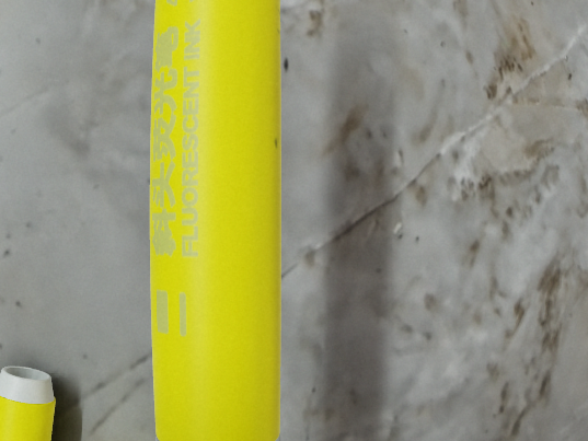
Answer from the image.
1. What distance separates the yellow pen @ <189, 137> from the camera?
0.055 meters
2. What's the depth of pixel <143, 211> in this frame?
0.128 meters
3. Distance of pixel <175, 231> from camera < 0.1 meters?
yes
